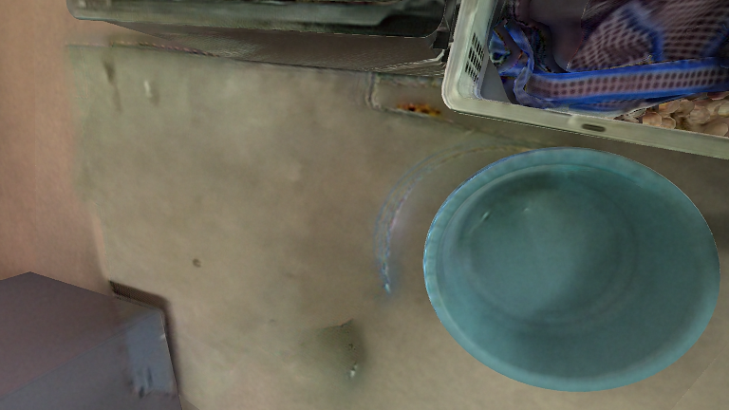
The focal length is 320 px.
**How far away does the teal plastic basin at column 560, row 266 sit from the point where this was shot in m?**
0.503 meters.

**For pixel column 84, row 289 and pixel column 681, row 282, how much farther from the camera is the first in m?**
0.579 meters.

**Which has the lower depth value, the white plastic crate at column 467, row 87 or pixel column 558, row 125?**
Pixel column 558, row 125.

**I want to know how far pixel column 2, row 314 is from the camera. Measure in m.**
0.831 meters.

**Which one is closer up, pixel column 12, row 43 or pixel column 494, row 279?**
Pixel column 494, row 279.

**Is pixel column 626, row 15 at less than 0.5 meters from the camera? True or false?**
True.

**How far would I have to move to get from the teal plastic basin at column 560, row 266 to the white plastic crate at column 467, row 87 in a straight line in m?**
0.315 meters.

